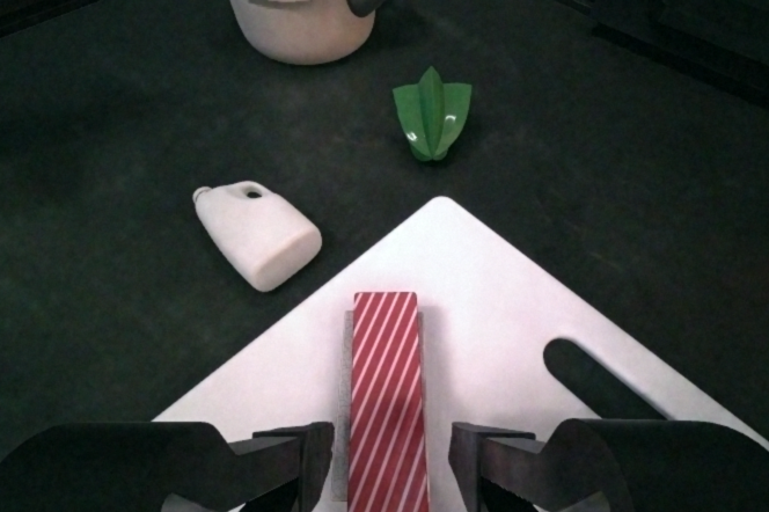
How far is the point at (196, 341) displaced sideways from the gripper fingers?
Compared with the fingertips, the point at (196, 341) sits off to the side by 9.3 centimeters left.

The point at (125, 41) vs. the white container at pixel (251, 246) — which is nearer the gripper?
Measured against the point at (125, 41) and the white container at pixel (251, 246), the gripper tips sit closer to the white container at pixel (251, 246).

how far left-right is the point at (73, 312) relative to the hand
The side offset from the fingertips to the point at (73, 312) works out to 15.8 centimeters left.

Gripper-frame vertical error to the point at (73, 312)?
The TCP, moving up or down in the gripper's own frame to center on the point at (73, 312), needs to go 4.3 centimeters up.

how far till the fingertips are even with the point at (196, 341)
Moving straight along its axis, the tool tip reaches the level of the point at (196, 341) after 5.2 centimeters.

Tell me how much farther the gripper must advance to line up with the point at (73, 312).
The approach depth from the fingertips to the point at (73, 312) is about 5.7 centimeters.

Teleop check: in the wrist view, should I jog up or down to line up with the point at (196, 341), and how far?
Relative to where the jaws point in the wrist view, the point at (196, 341) is 2.9 centimeters up.

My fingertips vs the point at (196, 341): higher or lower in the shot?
The fingertips are lower in the shot.

